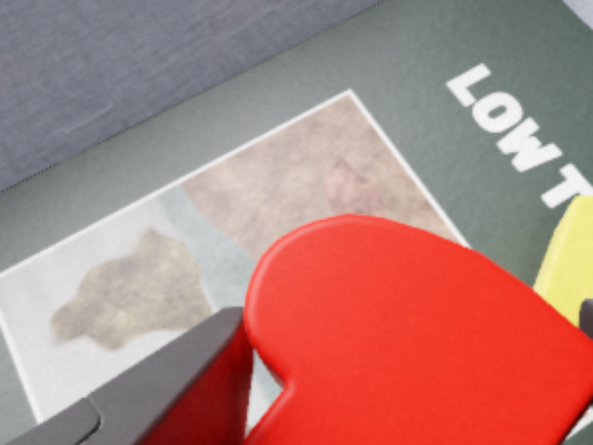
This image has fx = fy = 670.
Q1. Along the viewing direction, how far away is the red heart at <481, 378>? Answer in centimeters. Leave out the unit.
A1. 9.3

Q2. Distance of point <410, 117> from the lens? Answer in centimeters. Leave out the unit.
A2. 19.7

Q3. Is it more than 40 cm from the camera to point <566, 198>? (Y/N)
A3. N

